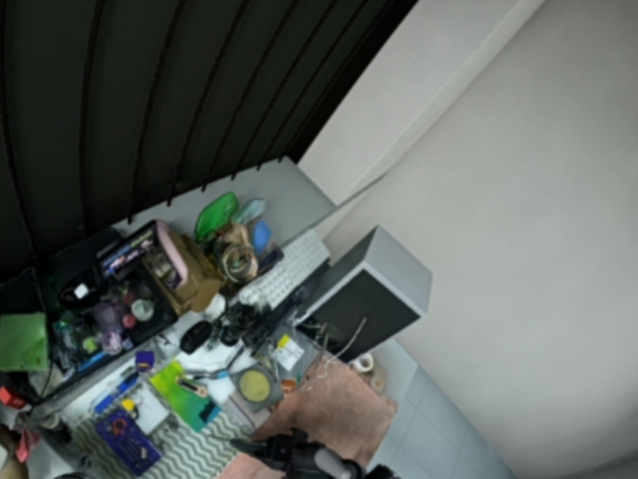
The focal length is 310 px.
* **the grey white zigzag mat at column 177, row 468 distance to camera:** 42.6 centimetres
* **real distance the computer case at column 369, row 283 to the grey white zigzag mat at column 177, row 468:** 55.4 centimetres
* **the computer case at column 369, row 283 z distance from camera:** 64.4 centimetres
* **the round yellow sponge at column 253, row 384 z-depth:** 61.2 centimetres
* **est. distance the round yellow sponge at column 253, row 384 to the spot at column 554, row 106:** 158.4 centimetres
